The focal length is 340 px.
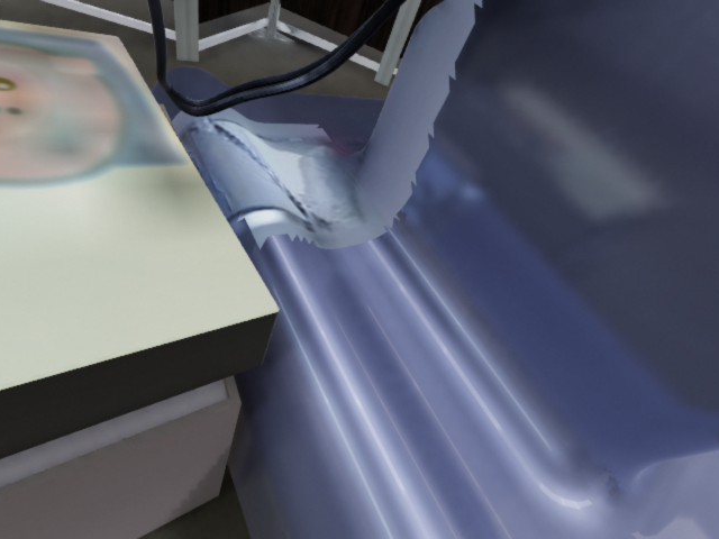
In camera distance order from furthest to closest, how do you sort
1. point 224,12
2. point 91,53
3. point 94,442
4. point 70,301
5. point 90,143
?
point 224,12, point 91,53, point 90,143, point 94,442, point 70,301

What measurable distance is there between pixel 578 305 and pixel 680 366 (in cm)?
5.1

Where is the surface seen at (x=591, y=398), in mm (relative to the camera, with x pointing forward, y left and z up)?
(208, -140, -78)

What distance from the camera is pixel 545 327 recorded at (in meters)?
0.22

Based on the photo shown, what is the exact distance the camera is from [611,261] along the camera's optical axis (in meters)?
0.18

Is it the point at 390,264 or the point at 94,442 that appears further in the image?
the point at 390,264

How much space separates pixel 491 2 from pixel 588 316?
0.642 ft

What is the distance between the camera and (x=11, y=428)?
0.12 metres

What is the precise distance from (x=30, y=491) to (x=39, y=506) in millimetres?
31

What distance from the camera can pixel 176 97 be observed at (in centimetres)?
31.6

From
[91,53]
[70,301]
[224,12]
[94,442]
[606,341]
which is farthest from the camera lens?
[224,12]

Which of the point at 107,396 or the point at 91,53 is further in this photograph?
the point at 91,53

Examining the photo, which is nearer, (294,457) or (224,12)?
(294,457)

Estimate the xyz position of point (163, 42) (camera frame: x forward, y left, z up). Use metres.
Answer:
(0.219, 0.127, 0.147)

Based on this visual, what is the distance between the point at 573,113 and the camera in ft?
0.61

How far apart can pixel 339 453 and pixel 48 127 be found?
225 millimetres

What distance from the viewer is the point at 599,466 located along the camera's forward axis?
21.3cm

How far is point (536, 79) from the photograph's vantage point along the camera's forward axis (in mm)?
196

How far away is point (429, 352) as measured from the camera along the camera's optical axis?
25.3 centimetres

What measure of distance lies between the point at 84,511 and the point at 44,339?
154 millimetres

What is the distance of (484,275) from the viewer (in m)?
0.25

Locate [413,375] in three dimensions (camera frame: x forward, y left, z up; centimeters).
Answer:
(23.6, -3.7, -7.4)

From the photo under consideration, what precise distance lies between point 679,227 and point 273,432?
0.23 metres
